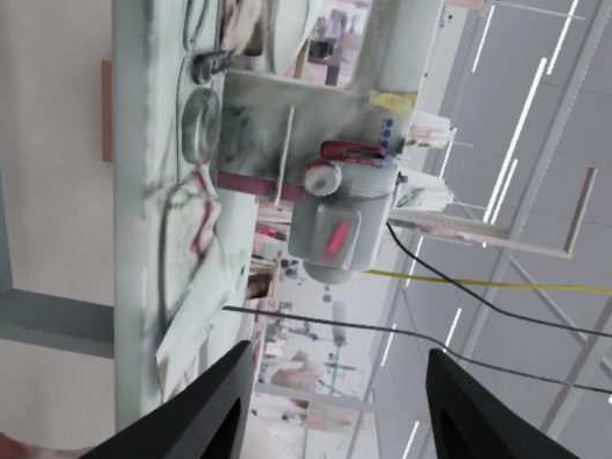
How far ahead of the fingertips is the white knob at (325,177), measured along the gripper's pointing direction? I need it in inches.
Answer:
roughly 12.0 inches
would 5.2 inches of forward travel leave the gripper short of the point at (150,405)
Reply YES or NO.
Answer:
YES
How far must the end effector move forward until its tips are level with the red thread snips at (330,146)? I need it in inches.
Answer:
roughly 12.1 inches
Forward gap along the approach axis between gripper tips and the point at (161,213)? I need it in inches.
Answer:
roughly 7.4 inches
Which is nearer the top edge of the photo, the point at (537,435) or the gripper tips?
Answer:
the gripper tips
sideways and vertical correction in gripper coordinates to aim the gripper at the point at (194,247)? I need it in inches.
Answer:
left by 5.5 inches / down by 3.5 inches
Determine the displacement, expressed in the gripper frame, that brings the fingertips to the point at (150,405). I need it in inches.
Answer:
left by 7.2 inches / down by 9.6 inches / forward by 7.2 inches
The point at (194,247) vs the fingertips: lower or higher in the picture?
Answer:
higher
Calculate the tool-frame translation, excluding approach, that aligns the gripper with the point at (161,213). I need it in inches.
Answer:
left by 5.7 inches / down by 1.4 inches
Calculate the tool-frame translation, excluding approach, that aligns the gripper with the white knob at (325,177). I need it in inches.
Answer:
left by 0.5 inches / down by 1.4 inches
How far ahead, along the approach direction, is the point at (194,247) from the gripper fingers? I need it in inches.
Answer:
roughly 9.1 inches
